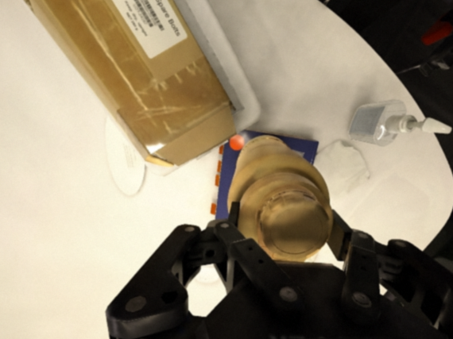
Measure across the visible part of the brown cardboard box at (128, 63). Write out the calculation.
Physical size ≈ 13.8 cm
Opposite edges: (93, 91), (185, 21)
Apparent size = sqrt((185 - 93)^2 + (91 - 21)^2) = 116 px
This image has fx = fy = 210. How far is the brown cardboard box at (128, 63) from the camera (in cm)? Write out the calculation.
Depth = focal length * physical size / apparent size = 210 * 13.8 / 116 = 25.0 cm
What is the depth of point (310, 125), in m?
0.433
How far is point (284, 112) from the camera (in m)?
0.423
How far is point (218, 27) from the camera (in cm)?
27.3
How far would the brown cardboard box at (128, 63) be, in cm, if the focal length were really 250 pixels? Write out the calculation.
Depth = focal length * physical size / apparent size = 250 * 13.8 / 116 = 29.7 cm
